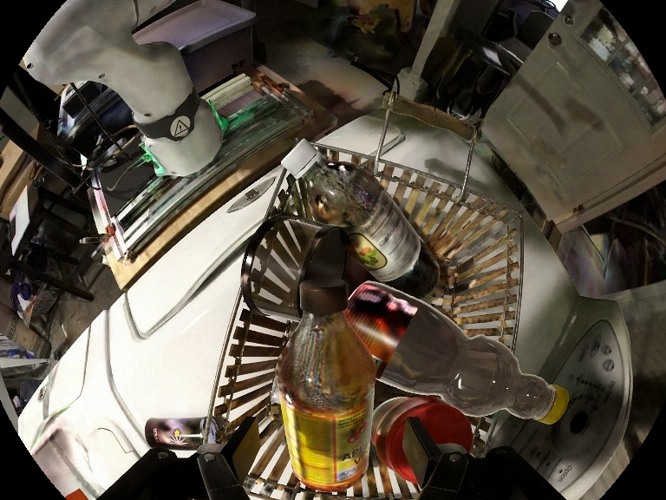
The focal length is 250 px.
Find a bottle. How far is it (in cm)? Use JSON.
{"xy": [373, 236], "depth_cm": 20.2}
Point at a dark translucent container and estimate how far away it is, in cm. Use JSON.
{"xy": [284, 261], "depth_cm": 16.6}
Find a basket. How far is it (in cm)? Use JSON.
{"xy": [456, 126], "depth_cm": 20.8}
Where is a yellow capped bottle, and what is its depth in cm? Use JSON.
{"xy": [421, 337], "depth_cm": 18.2}
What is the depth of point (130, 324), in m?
0.279
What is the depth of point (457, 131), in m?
0.212
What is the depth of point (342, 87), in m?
1.582
